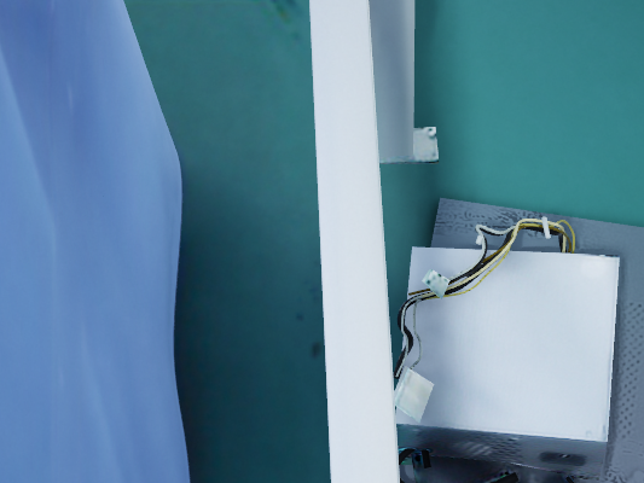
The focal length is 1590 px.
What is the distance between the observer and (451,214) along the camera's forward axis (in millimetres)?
1277

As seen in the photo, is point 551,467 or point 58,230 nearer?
point 58,230

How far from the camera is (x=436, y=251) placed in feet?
3.84

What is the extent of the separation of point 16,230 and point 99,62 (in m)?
0.29

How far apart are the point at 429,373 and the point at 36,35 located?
408 mm

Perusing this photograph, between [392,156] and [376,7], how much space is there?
0.726ft

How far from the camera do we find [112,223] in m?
1.04

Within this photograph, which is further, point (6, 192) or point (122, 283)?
point (122, 283)

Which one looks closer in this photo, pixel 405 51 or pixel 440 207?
pixel 405 51

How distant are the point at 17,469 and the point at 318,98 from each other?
0.24 metres

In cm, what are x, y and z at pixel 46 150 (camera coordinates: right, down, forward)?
(-14.6, -4.8, 84.5)

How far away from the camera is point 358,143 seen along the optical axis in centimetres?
78.9

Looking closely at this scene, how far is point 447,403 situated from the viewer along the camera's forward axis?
1.12 metres

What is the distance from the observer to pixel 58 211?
85.2cm

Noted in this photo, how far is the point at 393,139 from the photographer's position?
4.220 feet

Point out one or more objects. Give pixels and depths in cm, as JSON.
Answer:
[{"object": "white rail", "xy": [342, 151], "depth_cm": 78.8}]

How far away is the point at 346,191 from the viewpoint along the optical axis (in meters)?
0.78

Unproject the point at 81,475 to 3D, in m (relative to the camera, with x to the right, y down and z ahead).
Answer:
(-0.126, 0.122, 0.834)
